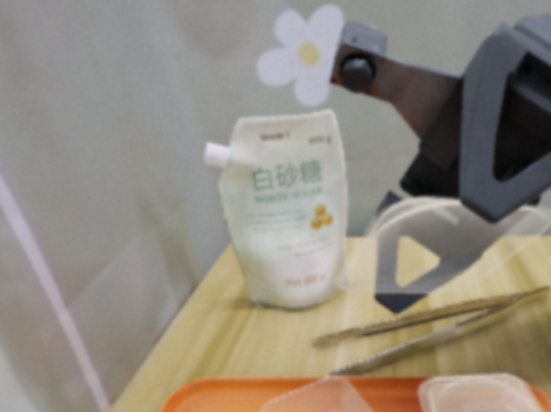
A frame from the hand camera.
- Give your best guess for how wide the white sugar pouch at (x=278, y=189) is. Round it. Tell me briefly.
- Somewhere near 13 centimeters.
- depth from camera for the white sugar pouch at (x=278, y=189)
Round it. Tell me briefly.
- Approximately 41 centimeters.
- The white sugar pouch at (x=278, y=189) length? Round it. Tell me briefly.
- That's around 19 centimeters.
- Looking at this photo, what's the depth of the clear container lid at (x=414, y=229)? Round it. Tell me briefly.
- Depth: 20 centimeters.
